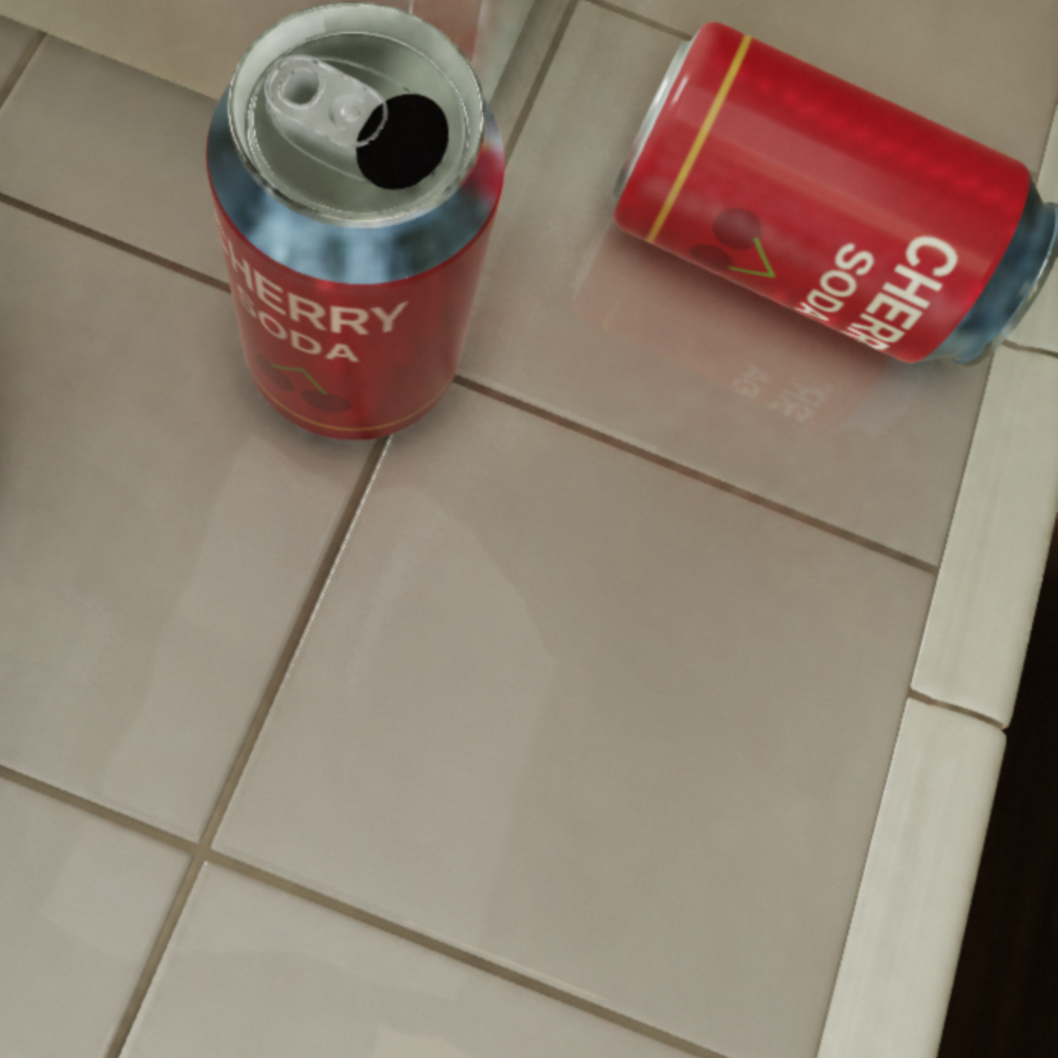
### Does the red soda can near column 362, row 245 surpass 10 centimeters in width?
no

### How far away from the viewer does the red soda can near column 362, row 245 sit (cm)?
approximately 23.6 centimeters

